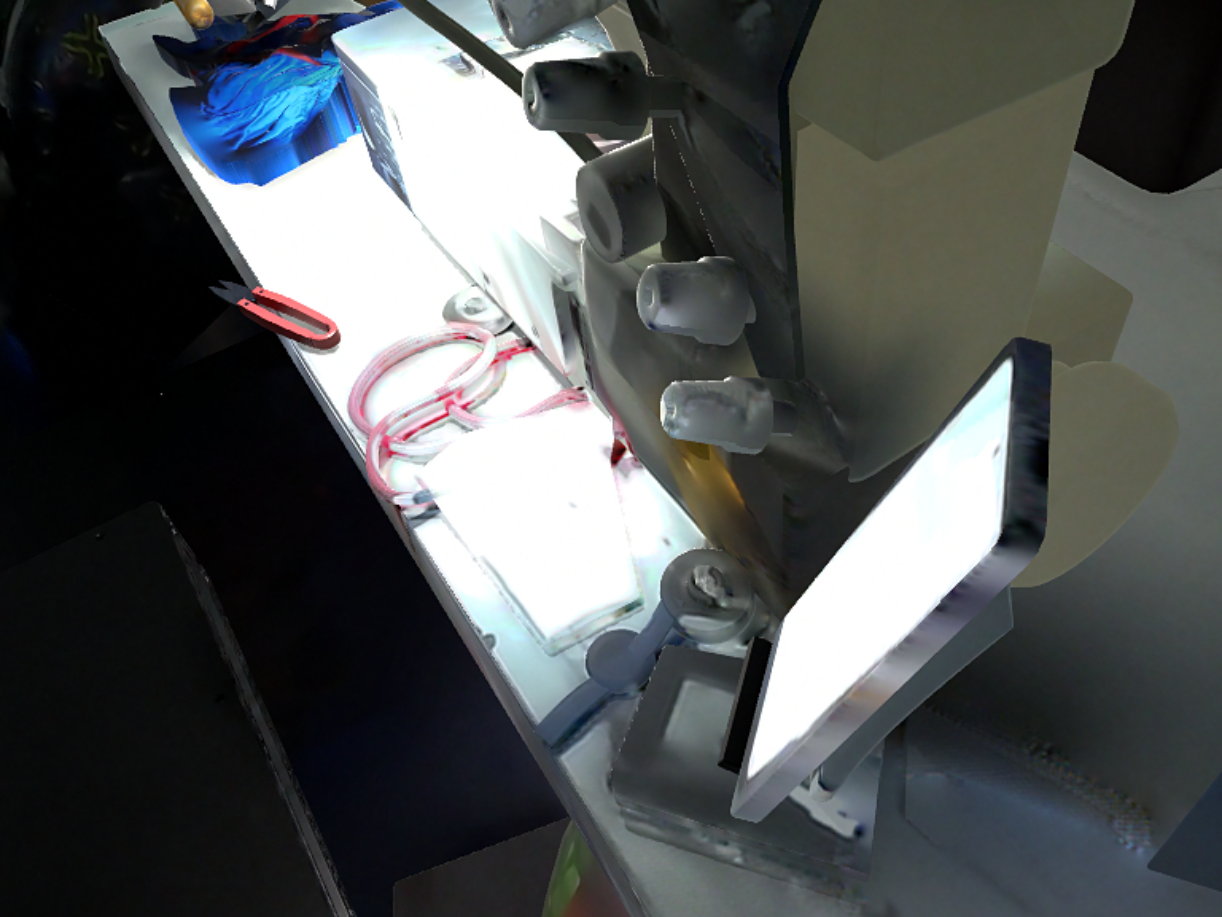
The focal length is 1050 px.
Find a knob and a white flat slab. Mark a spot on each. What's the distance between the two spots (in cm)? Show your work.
Knob: pixel (575, 86), depth: about 29.8 cm
White flat slab: pixel (559, 535), depth: about 48.8 cm
Gap in the image plane: about 14.2 cm
Depth gap = 48.8 - 29.8 = 19.0 cm
Distance = sqrt(gap in the image plane^2 + depth gap^2) = sqrt(14.2^2 + 19.0^2) = 23.7 cm
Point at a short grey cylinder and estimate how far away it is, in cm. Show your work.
Location: (611, 198)
Opposite edges: (611, 151), (629, 257)
Span in the image = sqrt((629 - 611)^2 + (257 - 151)^2) = 108 px
Physical span: about 3.9 cm
Depth = focal length * physical span / span in the image = 1050 * 3.9 / 108 = 37.9 cm
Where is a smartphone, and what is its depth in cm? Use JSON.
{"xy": [810, 704], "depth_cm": 31.8}
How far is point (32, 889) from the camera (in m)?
0.795
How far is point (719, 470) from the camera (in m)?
0.428
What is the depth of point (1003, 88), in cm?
29.5
